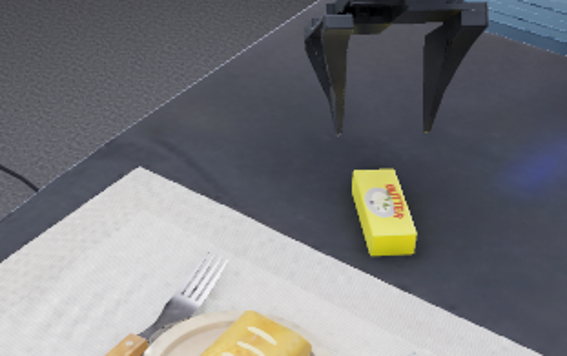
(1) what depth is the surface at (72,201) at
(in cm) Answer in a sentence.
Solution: From where the picture was taken, the surface at (72,201) is about 79.2 centimeters away.
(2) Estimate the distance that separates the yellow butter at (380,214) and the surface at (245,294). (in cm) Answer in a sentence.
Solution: A straight line from the yellow butter at (380,214) to the surface at (245,294) would be 12.6 centimeters long.
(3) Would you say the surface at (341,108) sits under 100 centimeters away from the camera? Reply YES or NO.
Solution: YES
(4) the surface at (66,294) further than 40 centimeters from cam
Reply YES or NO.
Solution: YES
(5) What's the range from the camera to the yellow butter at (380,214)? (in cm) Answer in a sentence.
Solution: Measured from the camera, the yellow butter at (380,214) is 75.9 centimeters away.
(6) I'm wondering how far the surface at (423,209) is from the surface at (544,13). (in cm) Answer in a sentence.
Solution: The surface at (544,13) and the surface at (423,209) sit about 42.5 centimeters from each other.
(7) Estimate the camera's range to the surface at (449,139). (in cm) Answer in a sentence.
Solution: The estimated depth of the surface at (449,139) from the camera is 88.7 centimeters.
